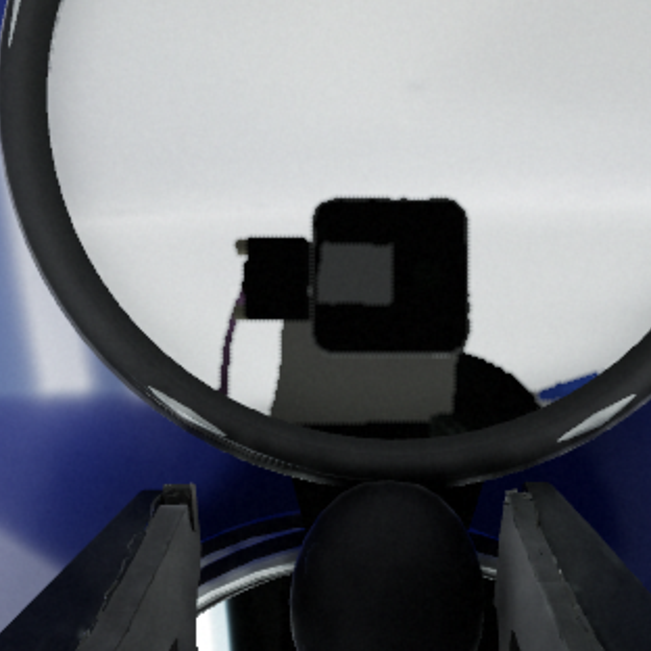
The image puts the surface at (x=378, y=322) at a depth of 10.1 centimeters.
The image puts the surface at (x=518, y=209) at a depth of 10.0 centimeters.
The image puts the round mirror at (x=499, y=17) at a depth of 10.0 centimeters.
